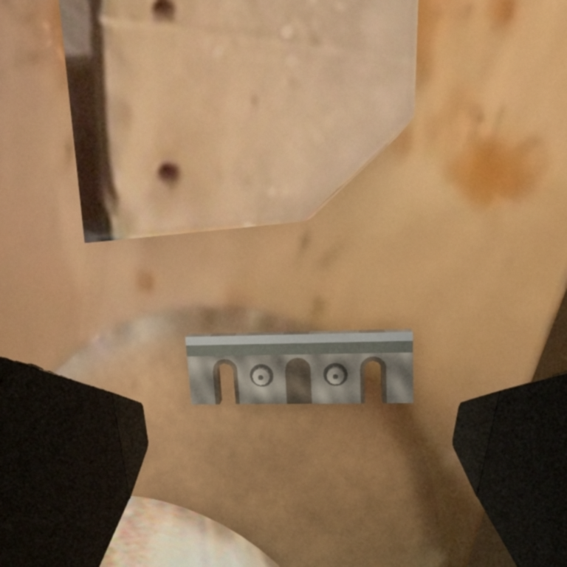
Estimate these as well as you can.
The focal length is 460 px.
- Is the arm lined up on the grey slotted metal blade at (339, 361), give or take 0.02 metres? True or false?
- false
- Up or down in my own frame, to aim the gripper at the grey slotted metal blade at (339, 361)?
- down
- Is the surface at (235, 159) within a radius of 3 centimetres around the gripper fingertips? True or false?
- false
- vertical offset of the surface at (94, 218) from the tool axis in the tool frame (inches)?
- 1.0 inches up
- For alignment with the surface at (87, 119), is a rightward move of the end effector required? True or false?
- false
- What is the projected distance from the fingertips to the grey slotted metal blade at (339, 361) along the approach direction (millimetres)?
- 65 millimetres
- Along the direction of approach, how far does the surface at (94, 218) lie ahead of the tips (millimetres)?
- 51 millimetres
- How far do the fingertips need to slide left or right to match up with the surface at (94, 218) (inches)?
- 2.3 inches left
